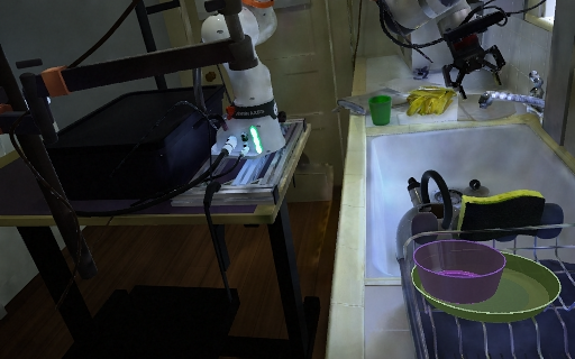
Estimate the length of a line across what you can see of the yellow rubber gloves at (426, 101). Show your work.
Real size ≈ 15.1 cm
Edge pixels: (407, 101), (452, 101)
Size in pixels = 452 - 407 = 45 px
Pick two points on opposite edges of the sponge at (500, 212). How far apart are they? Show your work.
Real size ≈ 5.1 cm
Edge pixels: (499, 194), (502, 227)
Size in pixels = sqrt((502 - 499)^2 + (227 - 194)^2) = 33 px
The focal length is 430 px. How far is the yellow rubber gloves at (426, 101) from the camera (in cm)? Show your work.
Depth = focal length * real size / size in pixels = 430 * 15.1 / 45 = 144.3 cm
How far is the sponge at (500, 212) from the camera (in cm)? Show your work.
Depth = focal length * real size / size in pixels = 430 * 5.1 / 33 = 66.5 cm
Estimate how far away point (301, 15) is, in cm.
235.4
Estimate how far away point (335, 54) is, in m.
2.363
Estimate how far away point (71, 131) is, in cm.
125.1
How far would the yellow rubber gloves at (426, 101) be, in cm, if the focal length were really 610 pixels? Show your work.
Depth = focal length * real size / size in pixels = 610 * 15.1 / 45 = 204.7 cm
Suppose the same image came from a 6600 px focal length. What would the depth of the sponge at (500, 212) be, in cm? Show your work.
Depth = focal length * real size / size in pixels = 6600 * 5.1 / 33 = 1020.0 cm
